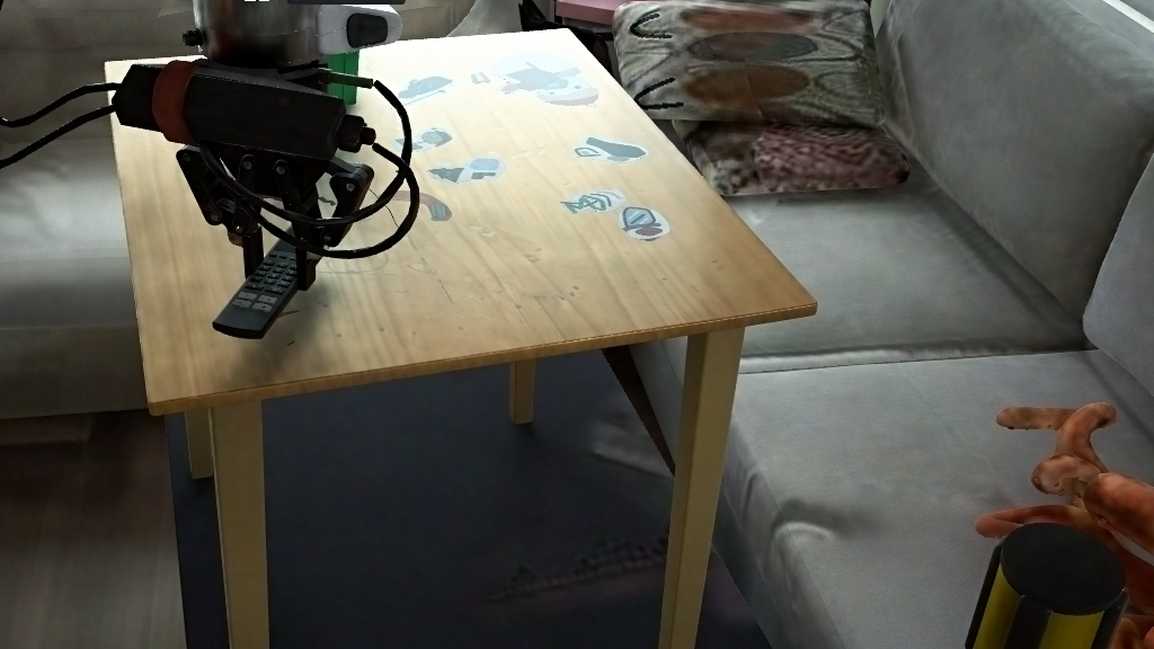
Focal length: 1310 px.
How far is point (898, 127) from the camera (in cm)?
249.0
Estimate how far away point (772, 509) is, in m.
1.636
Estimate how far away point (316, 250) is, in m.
0.808
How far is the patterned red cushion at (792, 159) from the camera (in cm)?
228.3
